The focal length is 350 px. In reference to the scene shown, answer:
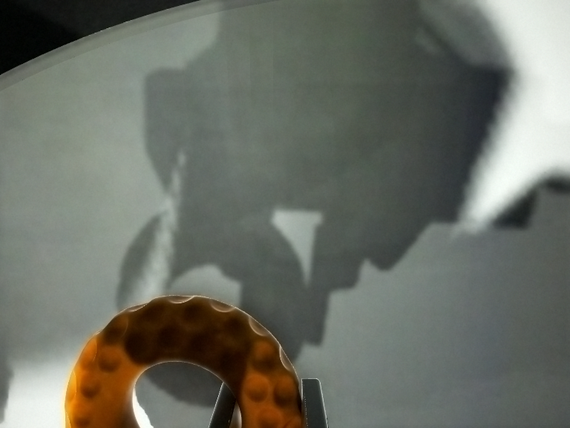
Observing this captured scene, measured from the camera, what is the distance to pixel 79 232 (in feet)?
0.544

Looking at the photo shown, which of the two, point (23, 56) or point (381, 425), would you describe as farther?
point (23, 56)

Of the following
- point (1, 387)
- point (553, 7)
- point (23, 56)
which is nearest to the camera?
point (553, 7)

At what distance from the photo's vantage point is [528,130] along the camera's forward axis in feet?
0.488

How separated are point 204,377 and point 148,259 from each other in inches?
2.40

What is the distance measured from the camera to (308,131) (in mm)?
156

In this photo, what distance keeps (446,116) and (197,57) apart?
0.113 m

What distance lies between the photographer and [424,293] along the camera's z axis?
6.10 inches

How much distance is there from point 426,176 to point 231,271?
0.096 meters

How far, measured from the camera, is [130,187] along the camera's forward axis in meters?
0.163

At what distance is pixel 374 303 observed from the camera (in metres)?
0.157

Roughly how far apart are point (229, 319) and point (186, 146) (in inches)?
3.20

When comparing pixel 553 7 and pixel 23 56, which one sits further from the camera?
pixel 23 56

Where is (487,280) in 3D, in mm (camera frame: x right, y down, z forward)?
(88, 29, 153)

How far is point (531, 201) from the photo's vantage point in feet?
0.491

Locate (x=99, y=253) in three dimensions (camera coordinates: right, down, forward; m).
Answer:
(-0.087, 0.019, 0.165)

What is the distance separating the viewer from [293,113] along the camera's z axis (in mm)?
156
